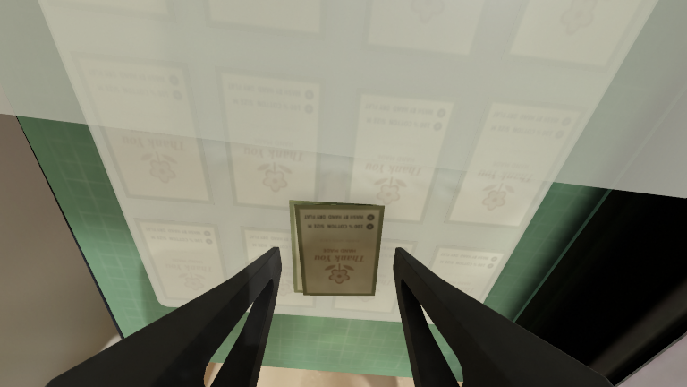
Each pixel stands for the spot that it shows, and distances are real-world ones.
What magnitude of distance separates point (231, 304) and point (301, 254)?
0.062 m

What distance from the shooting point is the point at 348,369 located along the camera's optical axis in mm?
200

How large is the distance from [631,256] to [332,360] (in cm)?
20.0

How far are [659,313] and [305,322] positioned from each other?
183 millimetres

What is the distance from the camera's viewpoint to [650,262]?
99mm

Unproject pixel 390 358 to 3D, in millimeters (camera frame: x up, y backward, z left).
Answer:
(-138, -192, -39)

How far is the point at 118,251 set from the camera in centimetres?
13.8

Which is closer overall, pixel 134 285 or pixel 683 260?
pixel 683 260

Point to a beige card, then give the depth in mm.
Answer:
[327,231], 120 mm

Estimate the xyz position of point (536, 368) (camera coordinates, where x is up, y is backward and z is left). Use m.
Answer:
(-0.033, -0.044, -0.037)

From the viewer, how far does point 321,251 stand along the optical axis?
0.126m

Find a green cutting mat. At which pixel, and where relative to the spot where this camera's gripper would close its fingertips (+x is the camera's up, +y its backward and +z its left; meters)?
(66,176), offset (0.040, 0.000, 0.136)

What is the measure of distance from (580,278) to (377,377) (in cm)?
51.0

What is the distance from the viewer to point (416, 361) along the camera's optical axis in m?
0.086

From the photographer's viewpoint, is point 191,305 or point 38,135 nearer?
point 191,305

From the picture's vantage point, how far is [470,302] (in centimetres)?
6.5

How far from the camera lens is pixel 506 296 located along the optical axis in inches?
6.17

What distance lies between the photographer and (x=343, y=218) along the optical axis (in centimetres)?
11.6
